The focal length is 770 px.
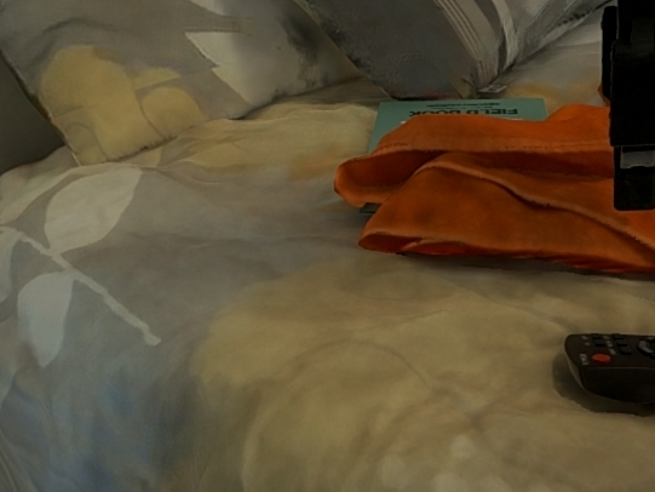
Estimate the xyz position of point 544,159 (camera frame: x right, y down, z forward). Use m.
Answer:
(0.154, -0.062, 0.584)

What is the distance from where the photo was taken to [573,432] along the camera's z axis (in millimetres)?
369

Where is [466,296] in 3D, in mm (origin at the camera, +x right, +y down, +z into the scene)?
(84, 31, 485)

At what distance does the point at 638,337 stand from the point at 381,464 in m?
0.16

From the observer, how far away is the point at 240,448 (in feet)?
1.36

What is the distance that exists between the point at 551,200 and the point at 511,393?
163 mm

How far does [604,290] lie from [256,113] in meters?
0.59

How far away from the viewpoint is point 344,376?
1.375ft

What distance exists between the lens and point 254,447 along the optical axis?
408mm

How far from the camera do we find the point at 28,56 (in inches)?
34.55

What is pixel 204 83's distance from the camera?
934 mm

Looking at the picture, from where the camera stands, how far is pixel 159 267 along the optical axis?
56.6 cm

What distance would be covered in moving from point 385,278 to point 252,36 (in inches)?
21.65

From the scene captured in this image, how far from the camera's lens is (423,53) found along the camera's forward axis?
82.6 cm

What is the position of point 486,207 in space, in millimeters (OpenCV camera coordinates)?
(104, -25, 532)

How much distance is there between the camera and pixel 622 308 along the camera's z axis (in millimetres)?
463

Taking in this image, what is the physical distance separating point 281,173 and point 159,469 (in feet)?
1.05
